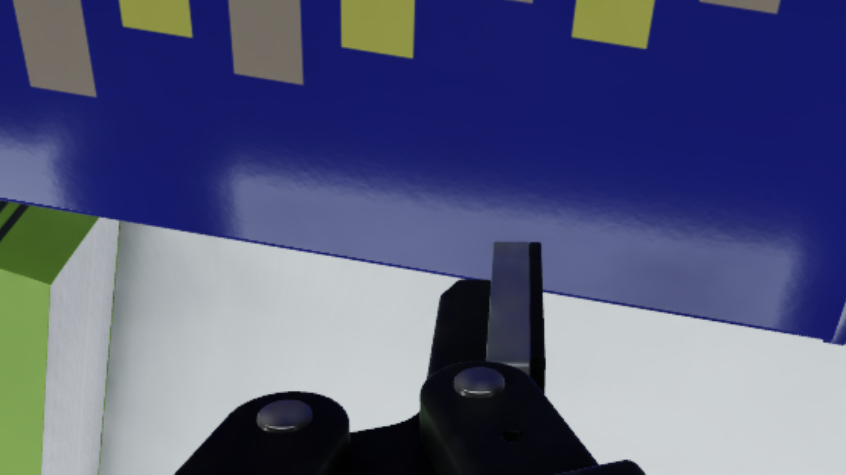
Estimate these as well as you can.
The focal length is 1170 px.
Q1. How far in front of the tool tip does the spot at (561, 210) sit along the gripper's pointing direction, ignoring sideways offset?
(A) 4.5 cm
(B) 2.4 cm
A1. (A) 4.5 cm

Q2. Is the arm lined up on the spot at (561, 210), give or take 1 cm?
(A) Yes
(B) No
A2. (B) No

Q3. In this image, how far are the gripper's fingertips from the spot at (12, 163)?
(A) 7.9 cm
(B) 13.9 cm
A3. (B) 13.9 cm

